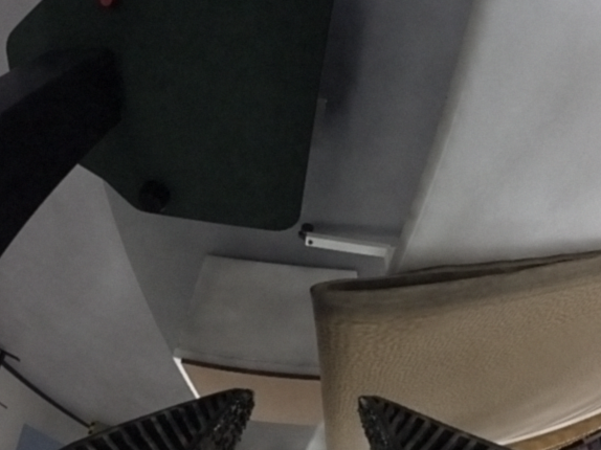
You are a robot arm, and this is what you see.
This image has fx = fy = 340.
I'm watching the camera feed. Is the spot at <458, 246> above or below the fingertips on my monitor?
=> above
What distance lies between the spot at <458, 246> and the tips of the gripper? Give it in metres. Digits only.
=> 0.053
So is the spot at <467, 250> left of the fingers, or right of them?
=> right
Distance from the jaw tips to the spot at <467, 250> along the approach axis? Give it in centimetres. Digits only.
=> 0.7
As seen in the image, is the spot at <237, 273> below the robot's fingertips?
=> no
